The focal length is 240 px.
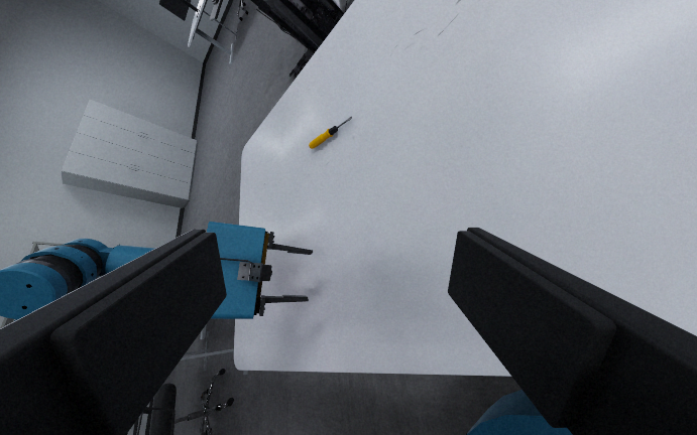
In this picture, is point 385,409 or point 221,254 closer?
point 221,254

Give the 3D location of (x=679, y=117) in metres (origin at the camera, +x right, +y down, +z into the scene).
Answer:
(0.272, -0.082, 0.209)

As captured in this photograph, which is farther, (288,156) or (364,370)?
(288,156)

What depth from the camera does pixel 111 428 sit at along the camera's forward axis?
0.035 metres

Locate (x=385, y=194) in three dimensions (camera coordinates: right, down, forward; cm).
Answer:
(6.0, -3.7, 40.4)

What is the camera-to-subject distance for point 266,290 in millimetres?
607

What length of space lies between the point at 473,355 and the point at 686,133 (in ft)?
0.879

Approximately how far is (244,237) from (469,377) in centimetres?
95.9

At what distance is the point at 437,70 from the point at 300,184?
371 mm

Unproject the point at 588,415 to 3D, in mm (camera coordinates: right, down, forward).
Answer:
(38, 32, 38)

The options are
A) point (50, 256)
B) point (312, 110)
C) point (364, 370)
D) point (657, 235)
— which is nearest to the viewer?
point (657, 235)

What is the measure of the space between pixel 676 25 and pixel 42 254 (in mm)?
660

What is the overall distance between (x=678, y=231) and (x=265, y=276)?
0.413m

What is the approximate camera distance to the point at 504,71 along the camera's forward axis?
315mm

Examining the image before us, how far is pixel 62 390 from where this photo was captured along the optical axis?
0.031 metres

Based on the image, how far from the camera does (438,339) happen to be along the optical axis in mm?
295

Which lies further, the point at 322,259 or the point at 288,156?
the point at 288,156

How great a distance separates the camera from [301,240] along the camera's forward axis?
54.7cm

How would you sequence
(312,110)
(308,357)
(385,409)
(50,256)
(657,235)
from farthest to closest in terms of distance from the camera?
(385,409), (312,110), (308,357), (50,256), (657,235)

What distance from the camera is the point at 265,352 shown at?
0.549m

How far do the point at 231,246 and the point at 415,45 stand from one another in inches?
18.12

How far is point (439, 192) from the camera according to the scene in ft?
1.111

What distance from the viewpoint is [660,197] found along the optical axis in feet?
0.671
